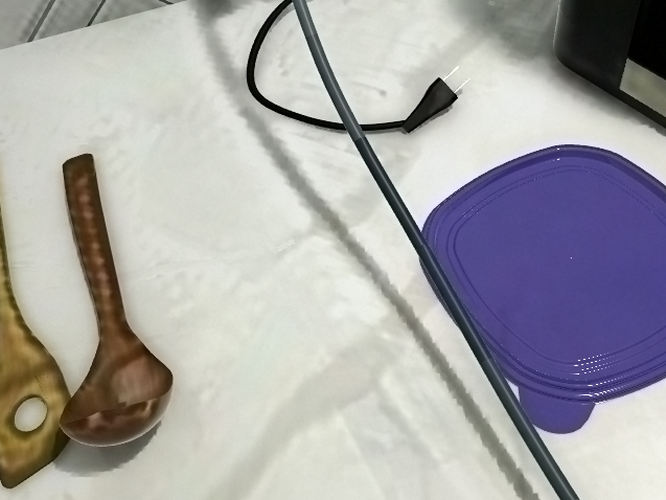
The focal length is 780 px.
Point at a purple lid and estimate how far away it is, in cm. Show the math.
Pixel: (650, 260)
Opposite edges: (524, 155), (657, 381)
Size in pixels = sqrt((657 - 524)^2 + (381 - 155)^2) = 262 px
Real size: about 17.0 cm
Depth = focal length * real size / size in pixels = 780 * 17.0 / 262 = 50.6 cm
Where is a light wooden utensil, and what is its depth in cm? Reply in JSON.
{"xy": [9, 364], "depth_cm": 54.1}
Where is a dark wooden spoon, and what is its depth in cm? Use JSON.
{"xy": [106, 398], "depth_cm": 50.8}
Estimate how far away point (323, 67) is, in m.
0.498
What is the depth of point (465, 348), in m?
0.484
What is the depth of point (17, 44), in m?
0.777
